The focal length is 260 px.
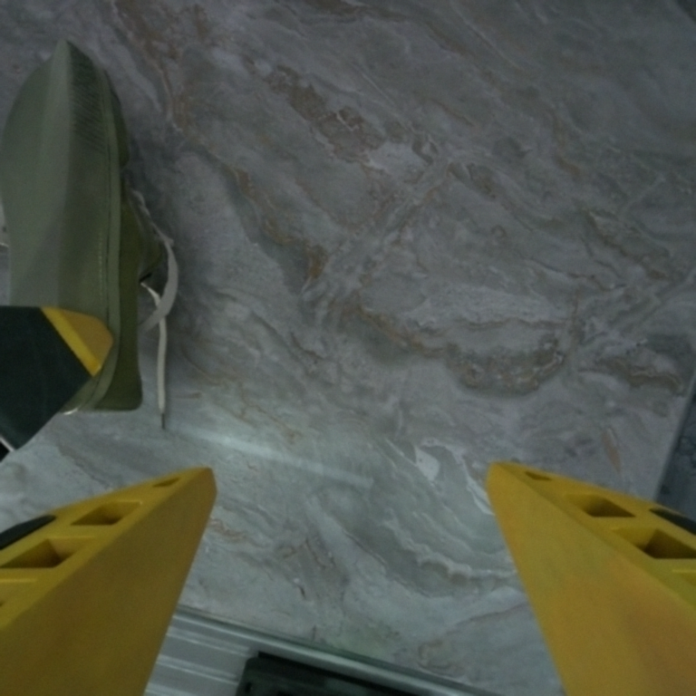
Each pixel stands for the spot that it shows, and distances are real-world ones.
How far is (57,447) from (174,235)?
22.8 cm

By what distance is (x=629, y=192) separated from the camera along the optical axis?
252 mm

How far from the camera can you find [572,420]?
0.844 feet

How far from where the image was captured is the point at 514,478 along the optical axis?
77 millimetres

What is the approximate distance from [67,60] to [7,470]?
1.107ft

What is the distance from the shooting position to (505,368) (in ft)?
0.834

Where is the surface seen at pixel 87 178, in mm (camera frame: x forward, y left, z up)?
(152, 152, 99)

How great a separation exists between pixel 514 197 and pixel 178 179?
0.316 m

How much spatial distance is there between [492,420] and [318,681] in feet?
0.980

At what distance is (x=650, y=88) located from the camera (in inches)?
9.84

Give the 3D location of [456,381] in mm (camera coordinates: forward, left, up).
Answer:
(253, -105, -33)

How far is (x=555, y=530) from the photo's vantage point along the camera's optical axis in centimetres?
6.2

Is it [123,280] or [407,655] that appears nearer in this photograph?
[123,280]

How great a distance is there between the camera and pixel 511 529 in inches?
3.08

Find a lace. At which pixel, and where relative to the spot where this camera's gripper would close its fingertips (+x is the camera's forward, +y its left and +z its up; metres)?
(170, 294), offset (0.104, 0.135, 0.084)

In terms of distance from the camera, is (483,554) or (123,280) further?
(483,554)

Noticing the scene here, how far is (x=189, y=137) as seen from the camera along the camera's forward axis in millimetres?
241
